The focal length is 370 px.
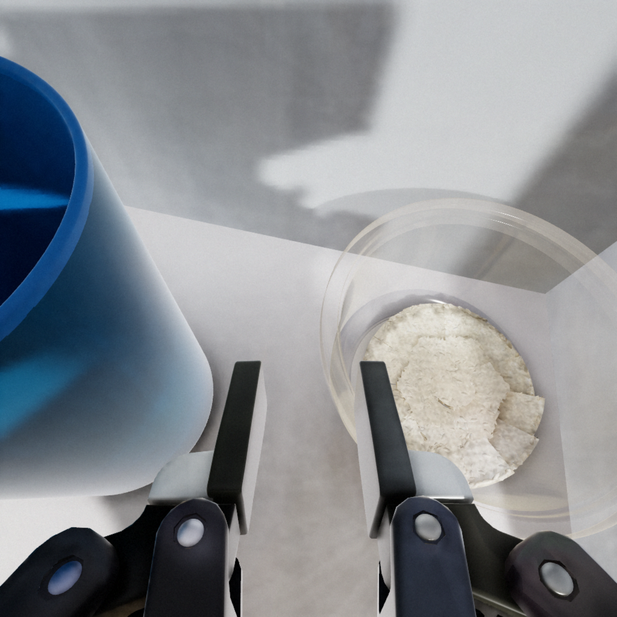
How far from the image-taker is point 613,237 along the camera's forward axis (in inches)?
7.52

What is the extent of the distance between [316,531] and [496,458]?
96 millimetres

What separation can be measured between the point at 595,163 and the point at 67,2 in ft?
0.737

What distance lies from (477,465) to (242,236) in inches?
7.55

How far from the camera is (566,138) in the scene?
0.151 meters

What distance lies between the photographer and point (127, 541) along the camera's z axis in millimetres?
67

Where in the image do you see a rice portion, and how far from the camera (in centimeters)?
[404, 332], 21.7 centimeters

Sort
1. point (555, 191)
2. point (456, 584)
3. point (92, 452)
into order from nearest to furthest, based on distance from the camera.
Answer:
point (456, 584) → point (92, 452) → point (555, 191)

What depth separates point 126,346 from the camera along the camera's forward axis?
88mm

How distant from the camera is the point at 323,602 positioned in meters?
0.163

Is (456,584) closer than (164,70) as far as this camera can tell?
Yes

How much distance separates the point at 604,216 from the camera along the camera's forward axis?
0.181 metres

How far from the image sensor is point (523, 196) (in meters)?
0.180

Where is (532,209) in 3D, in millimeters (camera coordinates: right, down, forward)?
(114, -50, 186)

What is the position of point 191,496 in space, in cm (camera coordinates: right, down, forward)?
(-2.3, 3.8, 7.4)

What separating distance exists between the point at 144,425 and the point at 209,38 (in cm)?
14.6

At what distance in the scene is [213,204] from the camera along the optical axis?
0.760ft

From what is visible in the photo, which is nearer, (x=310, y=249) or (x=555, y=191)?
(x=555, y=191)
